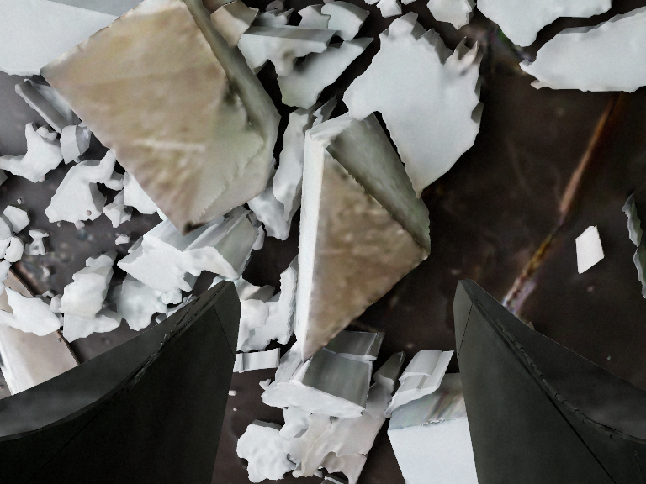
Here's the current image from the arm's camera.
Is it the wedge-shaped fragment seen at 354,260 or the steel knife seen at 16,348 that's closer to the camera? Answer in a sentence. The wedge-shaped fragment is closer.
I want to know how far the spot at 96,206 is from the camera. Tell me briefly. Roughly 0.211 m.
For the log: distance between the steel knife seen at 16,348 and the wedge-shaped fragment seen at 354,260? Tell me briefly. Around 0.140 m.
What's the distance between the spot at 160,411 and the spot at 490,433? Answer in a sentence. I get 0.058 m.
